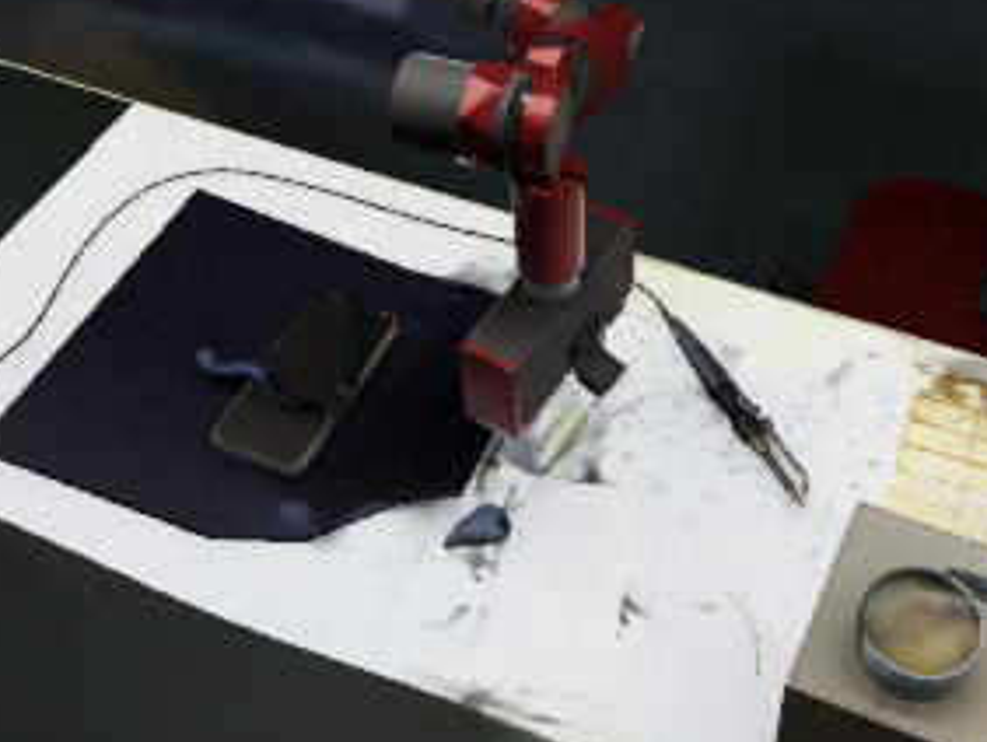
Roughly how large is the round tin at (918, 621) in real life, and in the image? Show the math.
True span: about 7.7 cm
Endpoints: (918, 567), (918, 702)
Span in pixels = 702 - 567 = 135 px
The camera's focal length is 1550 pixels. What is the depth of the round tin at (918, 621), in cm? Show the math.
Depth = focal length * true span / span in pixels = 1550 * 7.7 / 135 = 88.4 cm
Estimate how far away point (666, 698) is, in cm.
105.2
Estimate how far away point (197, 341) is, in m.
1.258
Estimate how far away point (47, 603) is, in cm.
109.7
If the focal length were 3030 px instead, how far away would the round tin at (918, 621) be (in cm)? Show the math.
Depth = focal length * true span / span in pixels = 3030 * 7.7 / 135 = 172.8 cm
